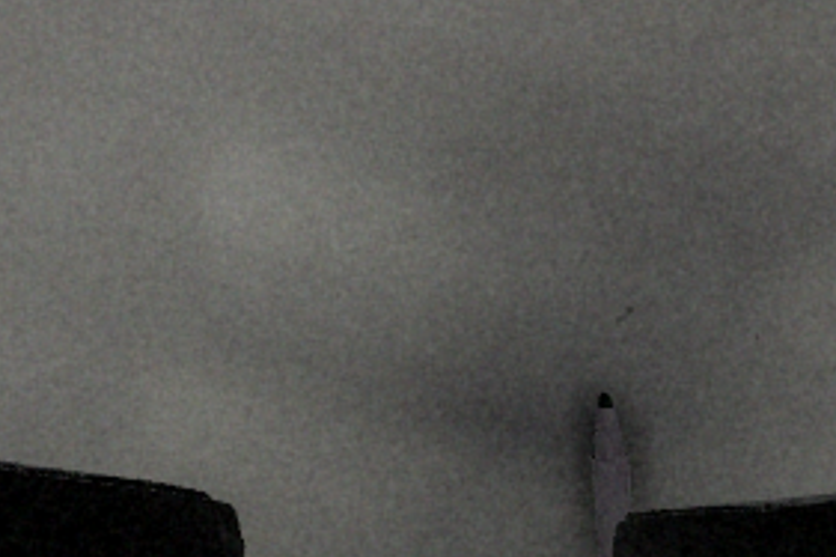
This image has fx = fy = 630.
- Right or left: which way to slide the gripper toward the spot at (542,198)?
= right
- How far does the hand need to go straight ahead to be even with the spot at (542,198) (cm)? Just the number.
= 9.5
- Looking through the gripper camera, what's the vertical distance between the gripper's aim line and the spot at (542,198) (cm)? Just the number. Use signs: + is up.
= 1.6
